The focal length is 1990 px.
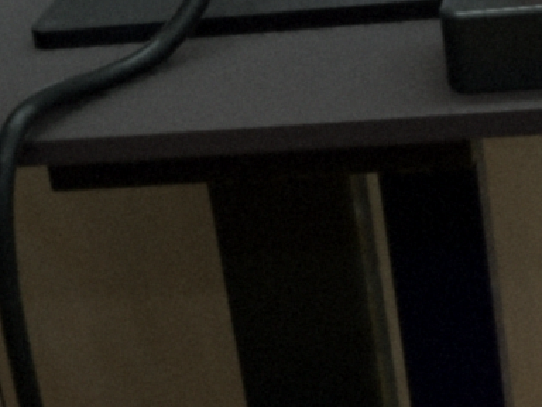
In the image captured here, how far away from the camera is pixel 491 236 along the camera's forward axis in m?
1.637

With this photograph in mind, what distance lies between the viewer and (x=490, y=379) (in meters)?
1.650

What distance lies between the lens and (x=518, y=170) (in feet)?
6.403

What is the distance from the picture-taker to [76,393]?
2.165m

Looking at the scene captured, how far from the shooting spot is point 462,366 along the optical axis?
1650 mm

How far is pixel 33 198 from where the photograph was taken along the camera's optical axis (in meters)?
2.071

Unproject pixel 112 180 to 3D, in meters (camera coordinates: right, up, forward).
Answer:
(-0.089, 0.013, 1.110)

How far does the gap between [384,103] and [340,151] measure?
0.196ft

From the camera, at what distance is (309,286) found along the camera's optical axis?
1.125m

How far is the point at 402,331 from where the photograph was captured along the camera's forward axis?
164.7 cm

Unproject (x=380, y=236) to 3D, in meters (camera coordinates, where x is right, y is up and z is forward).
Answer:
(0.110, -0.033, 2.011)

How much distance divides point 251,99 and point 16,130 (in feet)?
0.415

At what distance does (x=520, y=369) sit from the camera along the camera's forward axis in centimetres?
204.6

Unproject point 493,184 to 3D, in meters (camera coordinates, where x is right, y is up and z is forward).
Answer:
(0.218, 0.019, 1.963)
